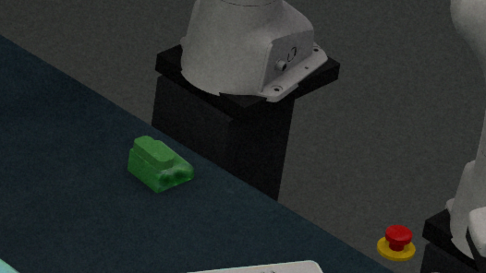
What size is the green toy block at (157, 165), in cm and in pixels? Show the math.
True span ≈ 8.0 cm
Endpoints: (133, 146), (180, 184)
Span in the image = √((180 − 133)² + (184 − 146)²) = 60 px
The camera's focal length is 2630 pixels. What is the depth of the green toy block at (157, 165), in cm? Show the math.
Depth = focal length × true span / span in the image = 2630 × 8.0 / 60 = 350.7 cm
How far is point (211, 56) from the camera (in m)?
3.64
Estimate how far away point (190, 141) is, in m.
3.71
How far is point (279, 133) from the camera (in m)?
3.76
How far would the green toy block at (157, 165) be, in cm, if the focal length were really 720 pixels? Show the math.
Depth = focal length × true span / span in the image = 720 × 8.0 / 60 = 96.0 cm
